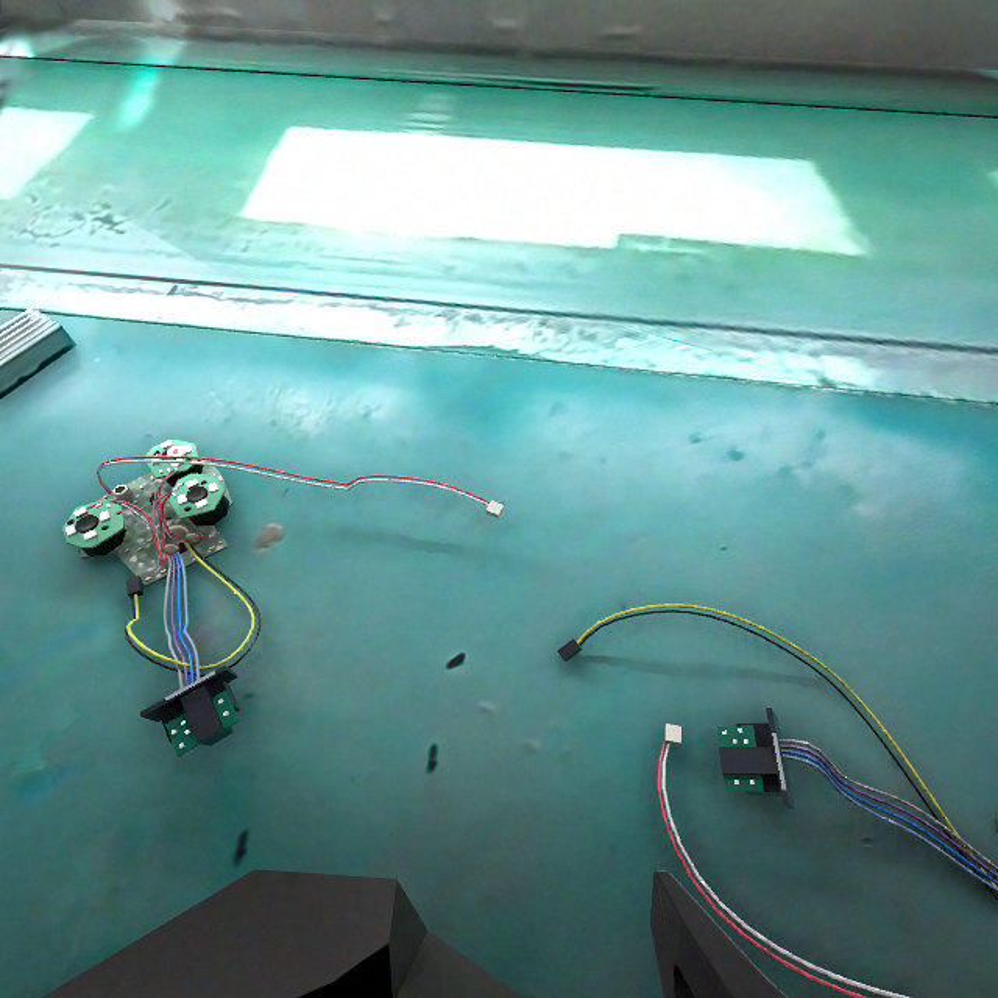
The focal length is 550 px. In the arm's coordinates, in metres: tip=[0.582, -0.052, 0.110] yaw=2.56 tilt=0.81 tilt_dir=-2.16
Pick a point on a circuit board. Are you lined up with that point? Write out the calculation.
Circuit board: pixel (186, 507)
Where the gripper would land if lowered vertically: (477, 889)
Gap right in the picture ≈ -0.112 m
Gap up in the picture ≈ 0.118 m
Picture right, in the arm's axes = (cos(yaw), sin(yaw)) = (cos(2.56), sin(2.56)) = (-0.836, 0.549)
Picture up, in the arm's axes = (-sin(yaw), cos(yaw)) = (-0.549, -0.836)
Move = gap right × picture right + gap up × picture up = -0.112 × (-0.836, 0.549) + 0.118 × (-0.549, -0.836) = (0.029, -0.160) m
Goal = tip + move = (0.582, -0.052) + (0.029, -0.160) = (0.611, -0.212) m
Length of the move = √(0.029² + (-0.160)²) = 0.163 m
Lined up (within 0.02 m)? 0.163 ≥ 0.02, so no
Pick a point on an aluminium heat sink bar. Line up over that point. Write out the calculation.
Aluminium heat sink bar: pixel (19, 348)
Where the gripper would land if lowered vertically: (477, 889)
Gap right in the picture ≈ -0.216 m
Gap up in the picture ≈ 0.205 m
Picture right, in the arm's axes = (cos(yaw), sin(yaw)) = (cos(2.56), sin(2.56)) = (-0.836, 0.549)
Picture up, in the arm's axes = (-sin(yaw), cos(yaw)) = (-0.549, -0.836)
Move = gap right × picture right + gap up × picture up = -0.216 × (-0.836, 0.549) + 0.205 × (-0.549, -0.836) = (0.068, -0.290) m
Goal = tip + move = (0.582, -0.052) + (0.068, -0.290) = (0.650, -0.342) m
Length of the move = √(0.068² + (-0.290)²) = 0.298 m
Already lined up (within 0.02 m)? 0.298 ≥ 0.02, so no
